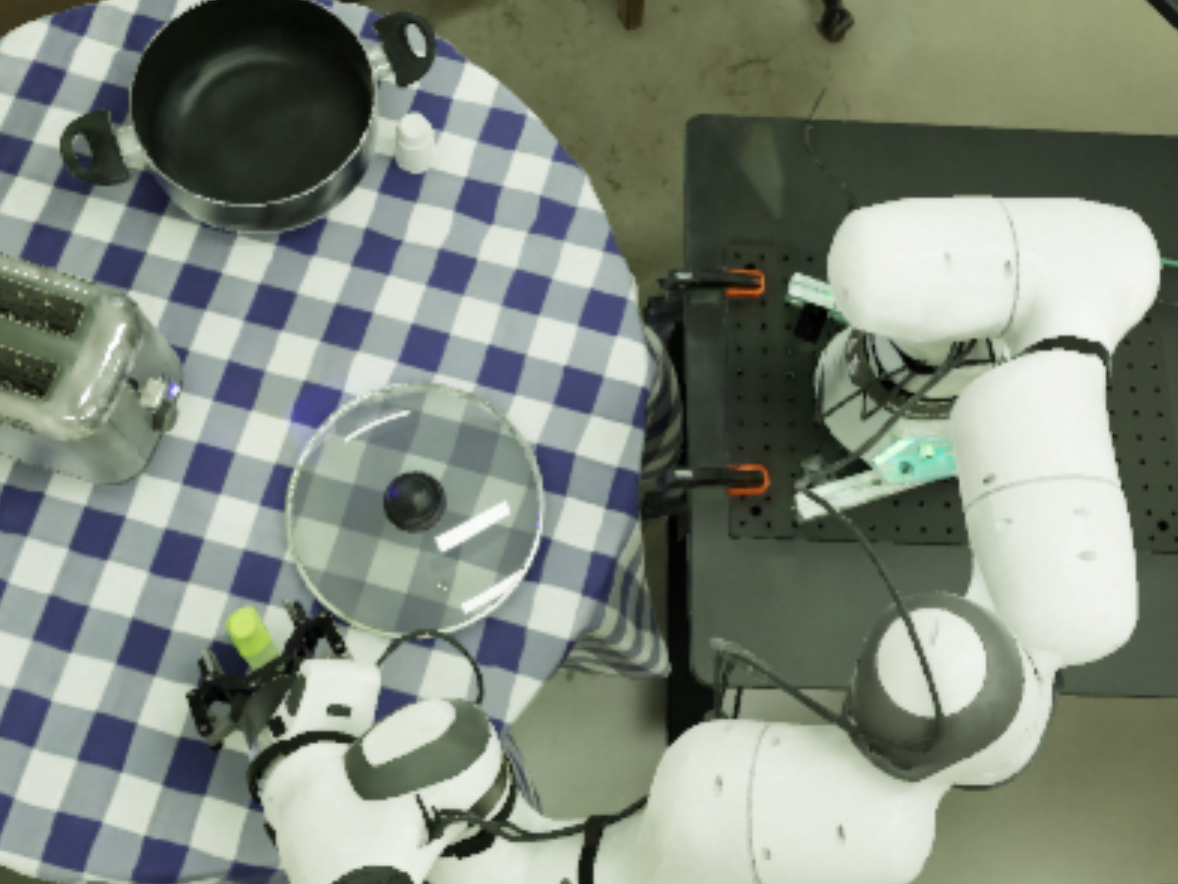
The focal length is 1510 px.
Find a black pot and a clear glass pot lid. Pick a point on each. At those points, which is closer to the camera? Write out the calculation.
Black pot: pixel (259, 70), depth ≈ 163.1 cm
Clear glass pot lid: pixel (439, 516), depth ≈ 142.8 cm
Depths: 142.8 < 163.1
Answer: clear glass pot lid
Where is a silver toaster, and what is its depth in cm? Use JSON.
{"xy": [25, 361], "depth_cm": 134.1}
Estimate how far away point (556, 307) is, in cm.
155.2
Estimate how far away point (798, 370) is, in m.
1.527
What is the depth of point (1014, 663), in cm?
95.7
